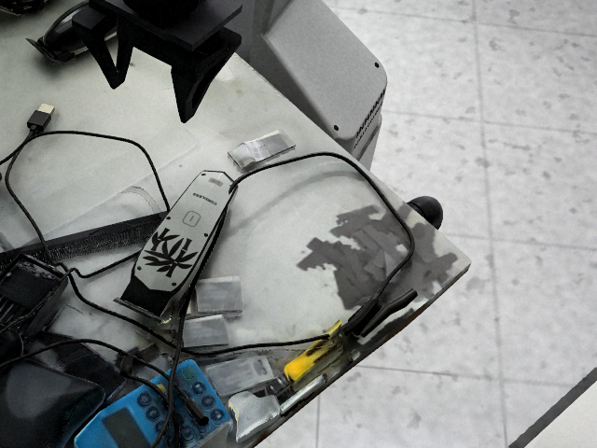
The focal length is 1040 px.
Looking at the picture, what's the actual width of the black-and-white trimmer at (176, 240)?
Options: 4.3 cm | 2.0 cm
4.3 cm
Compute the norm of the vector from the black long comb at (144, 222) to the black cable at (187, 352).
Options: 13.0 cm | 7.0 cm
13.0 cm
